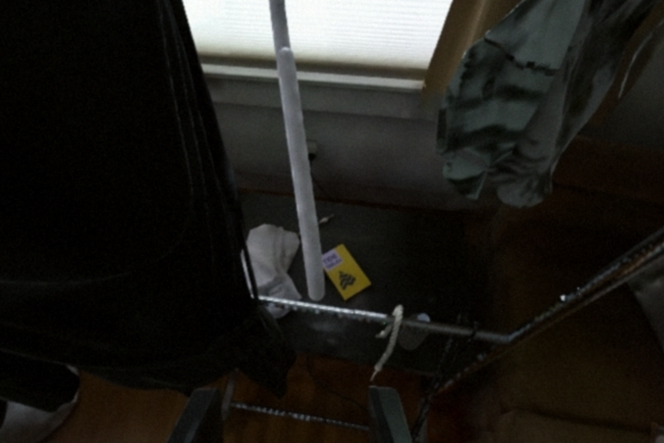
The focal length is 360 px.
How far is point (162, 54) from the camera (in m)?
0.365
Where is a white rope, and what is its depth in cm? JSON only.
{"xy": [395, 333], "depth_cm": 68.7}
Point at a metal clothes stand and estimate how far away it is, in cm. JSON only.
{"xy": [657, 249], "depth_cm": 38.2}
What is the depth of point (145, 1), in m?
0.340
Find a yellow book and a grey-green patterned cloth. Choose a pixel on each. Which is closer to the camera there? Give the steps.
Yellow book: pixel (335, 263), depth ≈ 120.9 cm
Grey-green patterned cloth: pixel (561, 30), depth ≈ 17.7 cm
Compare the depths: 17.7 < 120.9
Closer: grey-green patterned cloth
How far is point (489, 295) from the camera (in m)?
1.334
